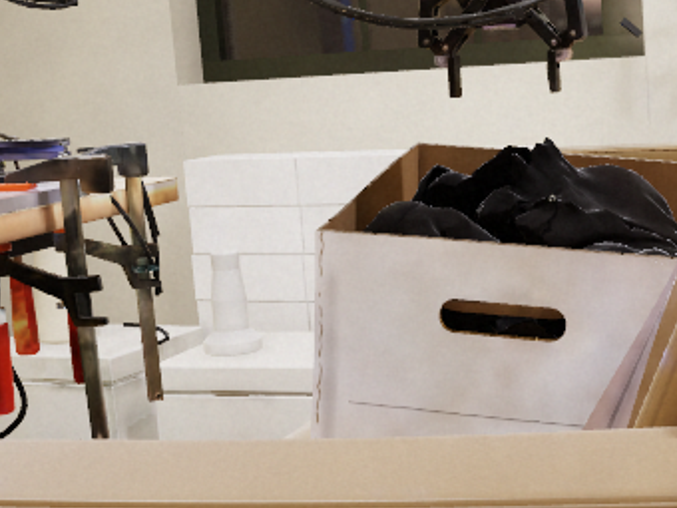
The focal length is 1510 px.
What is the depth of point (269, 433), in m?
2.94
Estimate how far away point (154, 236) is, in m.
1.54
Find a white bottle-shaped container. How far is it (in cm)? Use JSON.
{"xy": [231, 315], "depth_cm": 304.8}
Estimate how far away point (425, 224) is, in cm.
126.4
